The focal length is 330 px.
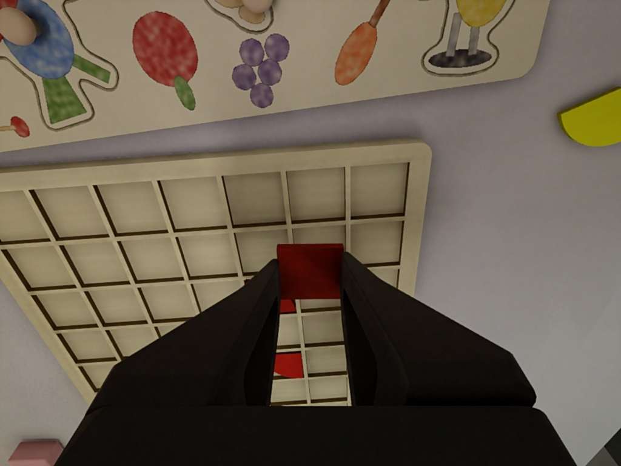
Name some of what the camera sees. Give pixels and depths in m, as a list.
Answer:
- yellow quarter round tile (587, 117): 0.142 m
- red quarter round tile (292, 364): 0.209 m
- red square tile (304, 267): 0.124 m

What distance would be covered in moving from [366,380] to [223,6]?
13.2 centimetres

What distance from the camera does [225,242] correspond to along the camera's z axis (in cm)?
16.4

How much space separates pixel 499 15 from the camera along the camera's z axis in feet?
0.388

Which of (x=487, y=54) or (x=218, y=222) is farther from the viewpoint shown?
(x=218, y=222)

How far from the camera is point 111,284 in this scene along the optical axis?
17.3cm

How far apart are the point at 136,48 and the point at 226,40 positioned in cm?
3.3

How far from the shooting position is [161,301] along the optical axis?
7.19 inches

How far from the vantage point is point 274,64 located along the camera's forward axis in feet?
0.407

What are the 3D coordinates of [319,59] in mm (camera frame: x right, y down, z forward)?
(4, -65, 124)

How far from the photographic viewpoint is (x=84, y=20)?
11.5 centimetres

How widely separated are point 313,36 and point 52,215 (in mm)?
141

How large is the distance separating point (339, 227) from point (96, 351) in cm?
16.8

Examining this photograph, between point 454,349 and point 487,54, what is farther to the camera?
point 487,54

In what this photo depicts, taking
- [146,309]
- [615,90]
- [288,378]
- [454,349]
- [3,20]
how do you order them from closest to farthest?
[454,349], [3,20], [615,90], [146,309], [288,378]

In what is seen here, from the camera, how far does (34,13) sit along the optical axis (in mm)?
114

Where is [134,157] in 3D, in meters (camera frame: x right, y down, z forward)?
(-0.078, -0.034, 0.147)

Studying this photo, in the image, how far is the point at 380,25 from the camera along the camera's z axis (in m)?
0.119
